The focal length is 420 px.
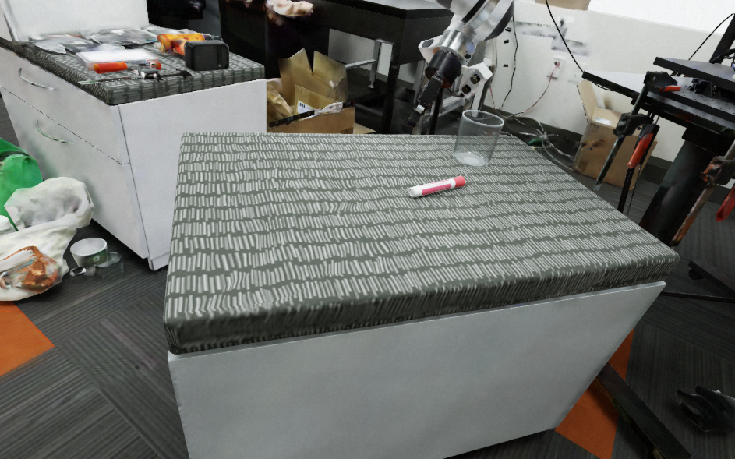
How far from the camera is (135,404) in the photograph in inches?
36.88

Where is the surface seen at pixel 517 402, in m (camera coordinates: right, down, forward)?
(0.289, 0.333, 0.801)

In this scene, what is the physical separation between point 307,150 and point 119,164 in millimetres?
588

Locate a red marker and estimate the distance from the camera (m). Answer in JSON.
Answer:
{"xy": [417, 192], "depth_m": 0.680}

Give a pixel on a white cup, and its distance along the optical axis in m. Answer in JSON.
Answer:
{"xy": [82, 249], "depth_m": 1.256}

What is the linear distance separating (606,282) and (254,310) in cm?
51.9

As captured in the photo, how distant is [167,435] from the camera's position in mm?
891

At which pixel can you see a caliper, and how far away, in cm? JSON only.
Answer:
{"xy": [144, 73], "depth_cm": 101.2}

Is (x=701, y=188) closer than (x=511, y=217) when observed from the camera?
No

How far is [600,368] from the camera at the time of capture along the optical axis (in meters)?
0.822

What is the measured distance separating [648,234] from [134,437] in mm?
1068

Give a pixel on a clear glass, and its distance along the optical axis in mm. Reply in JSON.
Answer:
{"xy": [473, 133], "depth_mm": 780}

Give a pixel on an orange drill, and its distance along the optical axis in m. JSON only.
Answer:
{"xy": [217, 53], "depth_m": 1.151}

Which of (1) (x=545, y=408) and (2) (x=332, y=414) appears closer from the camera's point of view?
(2) (x=332, y=414)

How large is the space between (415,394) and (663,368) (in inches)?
39.29

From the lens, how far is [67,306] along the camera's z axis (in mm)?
1140

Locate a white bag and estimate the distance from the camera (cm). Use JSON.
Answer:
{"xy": [18, 260], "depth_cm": 107.9}

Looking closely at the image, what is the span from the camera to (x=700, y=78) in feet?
2.831

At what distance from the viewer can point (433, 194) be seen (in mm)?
710

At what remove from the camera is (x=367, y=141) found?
854 mm

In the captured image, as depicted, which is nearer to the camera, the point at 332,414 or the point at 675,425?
the point at 332,414

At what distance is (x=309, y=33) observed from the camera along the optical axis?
2.272 m

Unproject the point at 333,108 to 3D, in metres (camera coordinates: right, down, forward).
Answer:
(-0.133, -0.480, 1.647)
